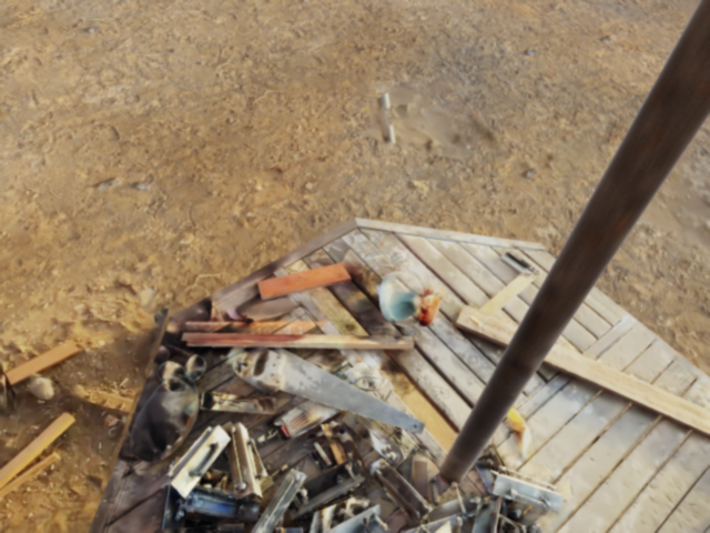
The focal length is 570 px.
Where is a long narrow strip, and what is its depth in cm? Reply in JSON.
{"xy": [232, 342], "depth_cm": 143.5}
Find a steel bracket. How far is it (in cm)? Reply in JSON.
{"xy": [485, 513], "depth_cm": 121.8}
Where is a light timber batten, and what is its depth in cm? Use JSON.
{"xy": [663, 405], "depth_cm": 143.7}
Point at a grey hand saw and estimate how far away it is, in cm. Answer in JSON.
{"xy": [282, 364], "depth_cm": 141.5}
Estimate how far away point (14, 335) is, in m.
2.17
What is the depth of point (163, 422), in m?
1.26
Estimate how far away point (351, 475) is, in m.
1.23
